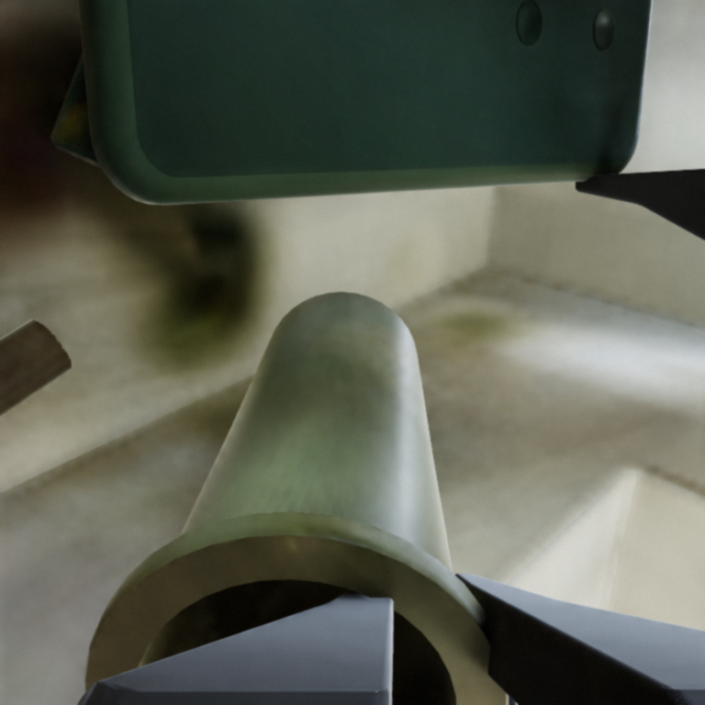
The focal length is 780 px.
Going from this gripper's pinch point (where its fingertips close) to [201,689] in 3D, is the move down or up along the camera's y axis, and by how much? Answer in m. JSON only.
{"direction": "up", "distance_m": 0.020}

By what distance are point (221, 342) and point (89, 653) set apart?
0.489 feet

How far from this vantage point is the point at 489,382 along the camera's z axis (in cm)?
24.6

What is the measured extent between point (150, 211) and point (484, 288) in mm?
151

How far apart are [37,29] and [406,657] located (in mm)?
148

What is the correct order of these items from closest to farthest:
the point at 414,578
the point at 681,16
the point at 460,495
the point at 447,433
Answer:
the point at 414,578, the point at 460,495, the point at 447,433, the point at 681,16

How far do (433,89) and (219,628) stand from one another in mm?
119

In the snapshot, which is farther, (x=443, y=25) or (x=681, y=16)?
(x=681, y=16)

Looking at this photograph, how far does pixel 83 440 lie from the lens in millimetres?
213

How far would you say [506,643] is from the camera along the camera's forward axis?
8.4 centimetres

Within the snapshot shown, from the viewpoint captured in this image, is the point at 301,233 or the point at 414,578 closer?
the point at 414,578

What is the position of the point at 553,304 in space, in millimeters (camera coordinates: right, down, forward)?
(77, -18, 297)

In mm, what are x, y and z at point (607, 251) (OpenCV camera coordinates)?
(96, -38, 292)

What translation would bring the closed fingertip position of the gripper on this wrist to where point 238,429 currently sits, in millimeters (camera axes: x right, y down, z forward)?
(-30, -27, 16)

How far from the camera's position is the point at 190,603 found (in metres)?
0.090

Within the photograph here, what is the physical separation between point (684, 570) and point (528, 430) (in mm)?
55

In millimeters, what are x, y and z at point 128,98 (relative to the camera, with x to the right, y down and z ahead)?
(-38, -43, 132)

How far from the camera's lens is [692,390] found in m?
0.240

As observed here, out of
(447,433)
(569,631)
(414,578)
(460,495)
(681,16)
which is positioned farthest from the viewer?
(681,16)

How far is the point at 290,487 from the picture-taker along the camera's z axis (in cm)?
10.4

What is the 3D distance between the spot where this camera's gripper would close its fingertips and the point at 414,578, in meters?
0.036

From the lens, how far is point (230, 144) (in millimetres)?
144

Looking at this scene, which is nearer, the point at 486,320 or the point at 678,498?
the point at 678,498

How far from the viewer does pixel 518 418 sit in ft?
0.748

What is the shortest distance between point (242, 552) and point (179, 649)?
3.6cm

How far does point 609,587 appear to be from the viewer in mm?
226

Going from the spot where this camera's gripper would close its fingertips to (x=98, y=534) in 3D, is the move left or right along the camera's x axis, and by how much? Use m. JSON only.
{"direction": "left", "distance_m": 0.071}
